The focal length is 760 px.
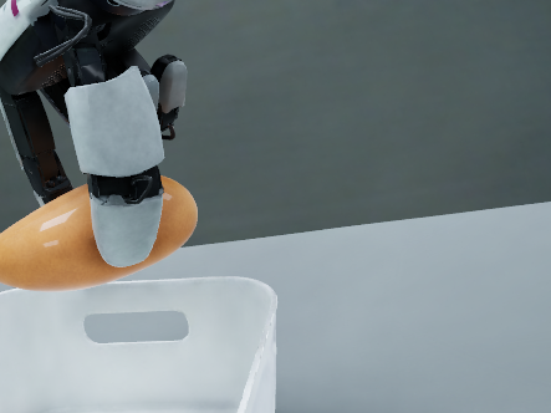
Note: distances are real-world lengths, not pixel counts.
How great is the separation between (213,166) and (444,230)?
35.4 centimetres

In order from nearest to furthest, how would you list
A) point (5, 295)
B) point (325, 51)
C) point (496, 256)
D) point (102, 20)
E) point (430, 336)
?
1. point (102, 20)
2. point (5, 295)
3. point (430, 336)
4. point (496, 256)
5. point (325, 51)

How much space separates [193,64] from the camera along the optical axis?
969 mm

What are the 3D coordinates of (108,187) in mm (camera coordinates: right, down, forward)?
(-80, -9, 370)

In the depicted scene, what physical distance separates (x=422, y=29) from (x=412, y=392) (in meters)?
0.615

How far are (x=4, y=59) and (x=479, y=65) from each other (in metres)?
0.759

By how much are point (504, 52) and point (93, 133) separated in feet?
2.600

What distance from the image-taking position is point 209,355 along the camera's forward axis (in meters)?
0.503

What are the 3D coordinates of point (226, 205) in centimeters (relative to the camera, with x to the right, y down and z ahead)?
(-6.5, -0.1, 103.1)

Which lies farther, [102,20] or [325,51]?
[325,51]

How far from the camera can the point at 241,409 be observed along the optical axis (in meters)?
0.339

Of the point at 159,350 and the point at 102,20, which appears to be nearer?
the point at 102,20

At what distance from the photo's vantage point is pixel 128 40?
0.429 metres

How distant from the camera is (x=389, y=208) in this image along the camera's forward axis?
1065 mm

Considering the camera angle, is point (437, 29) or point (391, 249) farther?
point (437, 29)

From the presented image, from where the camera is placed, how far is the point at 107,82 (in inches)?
14.12

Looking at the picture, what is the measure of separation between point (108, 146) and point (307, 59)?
2.168ft

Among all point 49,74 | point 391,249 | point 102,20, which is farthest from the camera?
point 391,249

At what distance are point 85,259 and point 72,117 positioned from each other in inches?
3.16

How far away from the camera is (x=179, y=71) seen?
435 millimetres

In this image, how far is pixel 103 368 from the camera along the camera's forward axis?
51.7 cm

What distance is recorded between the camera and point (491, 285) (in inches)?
25.49

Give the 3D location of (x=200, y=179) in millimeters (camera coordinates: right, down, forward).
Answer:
(-99, -35, 1015)
